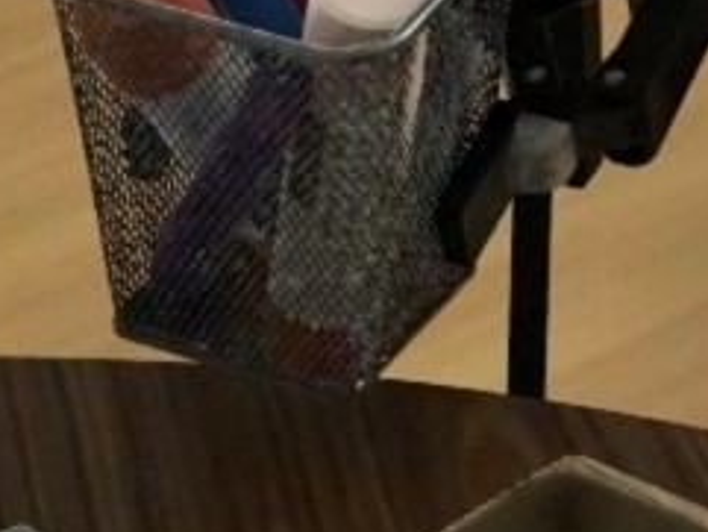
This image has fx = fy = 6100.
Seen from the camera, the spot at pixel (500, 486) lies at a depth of 1.47 m.
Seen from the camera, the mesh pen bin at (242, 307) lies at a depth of 1.48 m.
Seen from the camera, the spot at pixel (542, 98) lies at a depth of 1.46 m.
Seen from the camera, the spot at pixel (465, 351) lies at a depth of 3.22 m.
